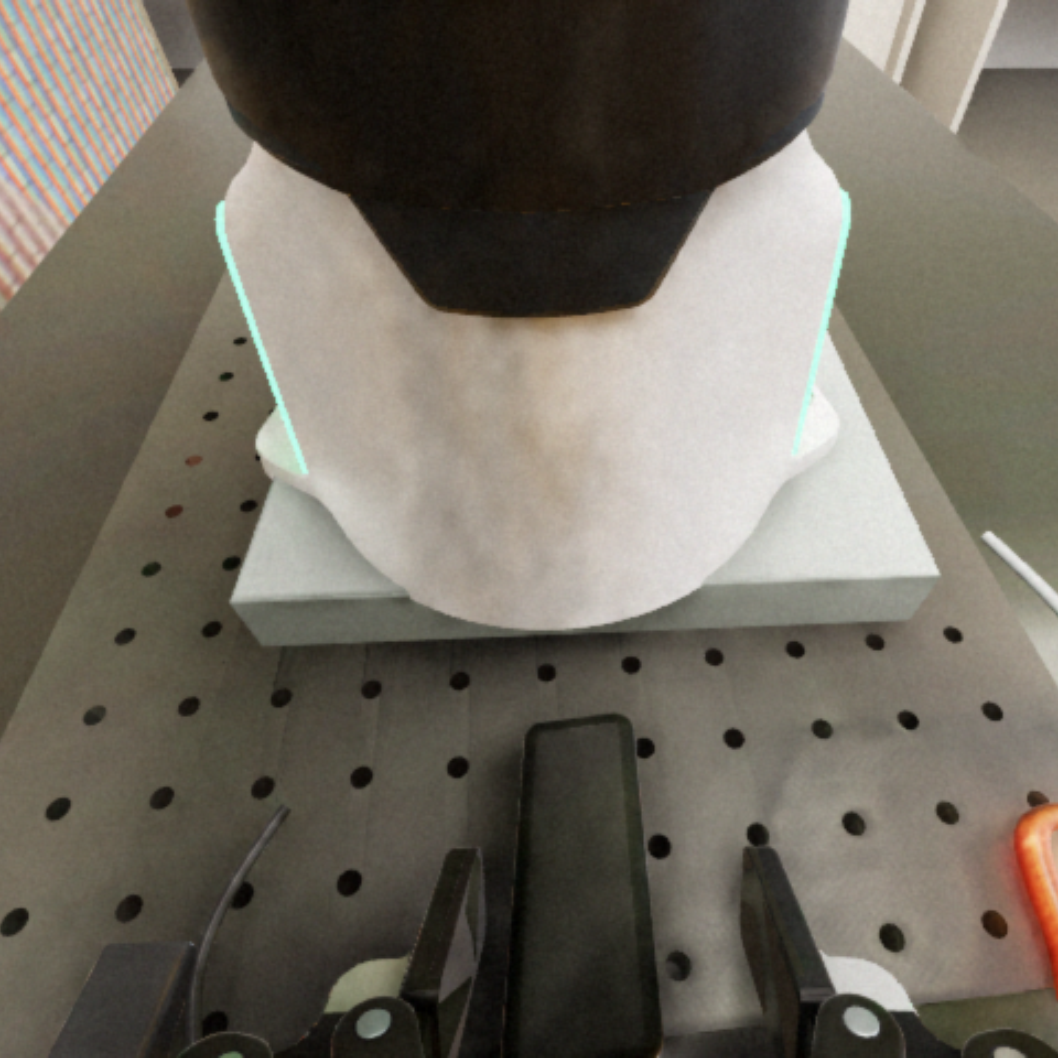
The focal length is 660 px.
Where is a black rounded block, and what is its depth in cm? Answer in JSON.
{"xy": [580, 829], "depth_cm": 15.1}
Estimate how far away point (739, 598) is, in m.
0.19
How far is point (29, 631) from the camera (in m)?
0.22
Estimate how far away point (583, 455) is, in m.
0.14
